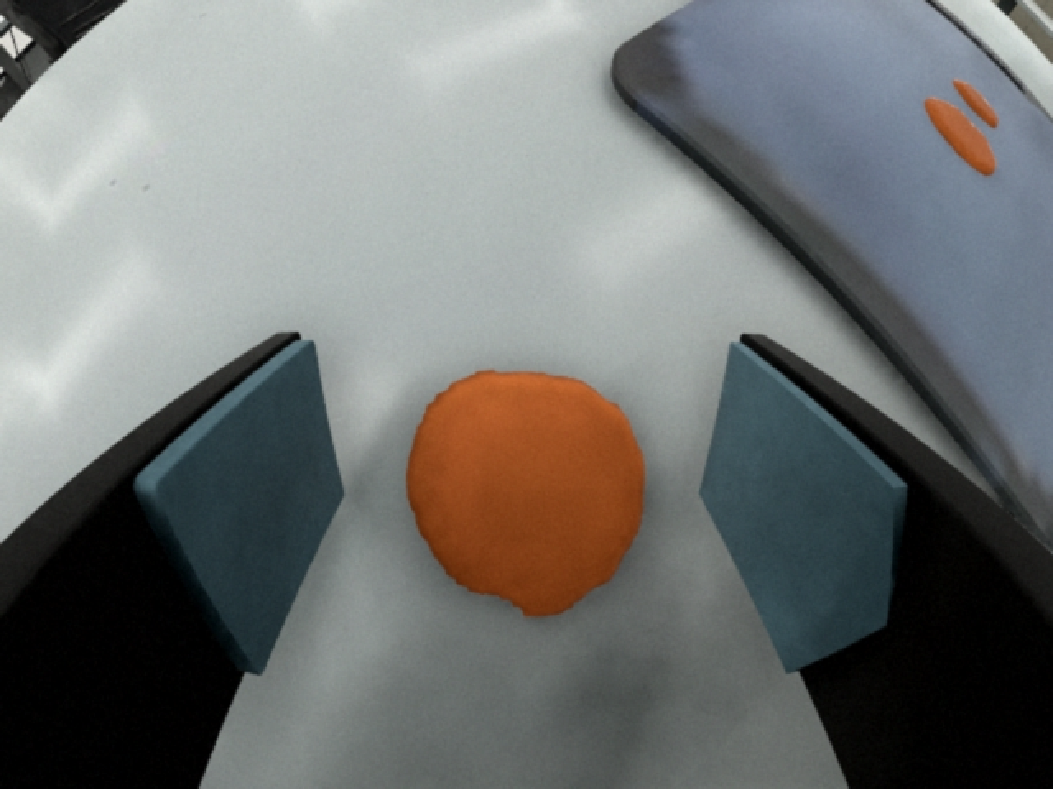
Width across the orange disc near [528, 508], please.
4.4 cm
